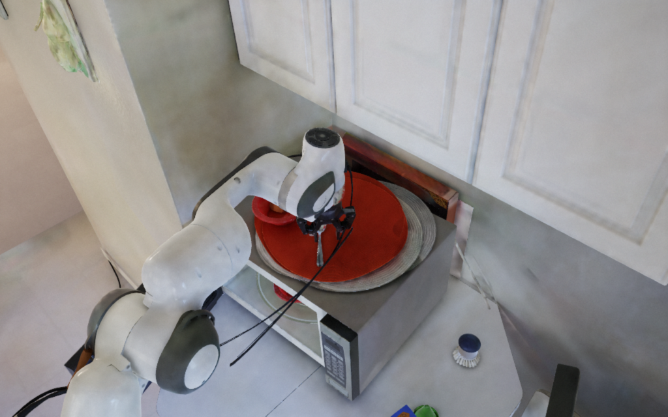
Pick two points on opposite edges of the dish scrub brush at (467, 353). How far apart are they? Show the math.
Real span: about 9.2 cm
Edges: (462, 365), (475, 335)
Span in the image = sqrt((475 - 462)^2 + (365 - 335)^2) = 33 px
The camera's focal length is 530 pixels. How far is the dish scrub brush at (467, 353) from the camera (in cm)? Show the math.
Depth = focal length * real span / span in the image = 530 * 9.2 / 33 = 147.8 cm
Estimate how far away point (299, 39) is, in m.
1.094
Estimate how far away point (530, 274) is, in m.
1.432
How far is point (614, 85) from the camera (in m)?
0.676
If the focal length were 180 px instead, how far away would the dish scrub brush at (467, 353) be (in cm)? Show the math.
Depth = focal length * real span / span in the image = 180 * 9.2 / 33 = 50.2 cm
